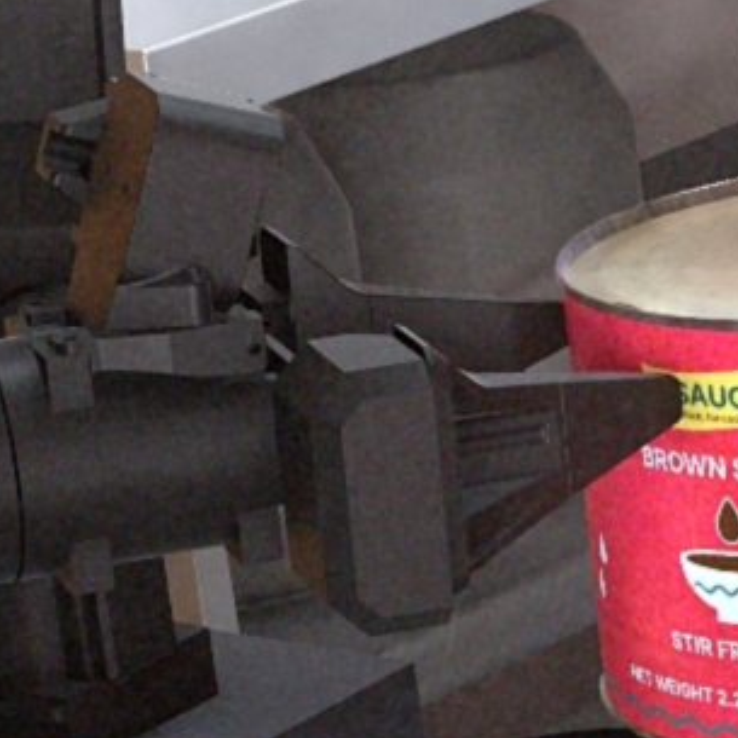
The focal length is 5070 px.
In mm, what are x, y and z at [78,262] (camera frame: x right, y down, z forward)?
(-69, -25, 1209)

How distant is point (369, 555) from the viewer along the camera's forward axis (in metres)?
1.128

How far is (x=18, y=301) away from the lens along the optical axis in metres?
1.354

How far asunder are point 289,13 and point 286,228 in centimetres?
26.8

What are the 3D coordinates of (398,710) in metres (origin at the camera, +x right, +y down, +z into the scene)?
(0.008, 0.096, 1.433)

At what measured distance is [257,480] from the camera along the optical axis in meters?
1.187

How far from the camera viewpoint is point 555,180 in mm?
2464

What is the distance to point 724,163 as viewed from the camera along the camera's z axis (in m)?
3.056

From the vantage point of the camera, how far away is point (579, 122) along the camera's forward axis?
2.478 meters

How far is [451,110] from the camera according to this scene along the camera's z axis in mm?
2454

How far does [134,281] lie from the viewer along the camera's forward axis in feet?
3.851

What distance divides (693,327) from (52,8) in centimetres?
24.6

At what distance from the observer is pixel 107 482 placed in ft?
3.858

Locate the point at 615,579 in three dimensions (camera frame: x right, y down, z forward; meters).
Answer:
(0.060, 0.051, 1.240)
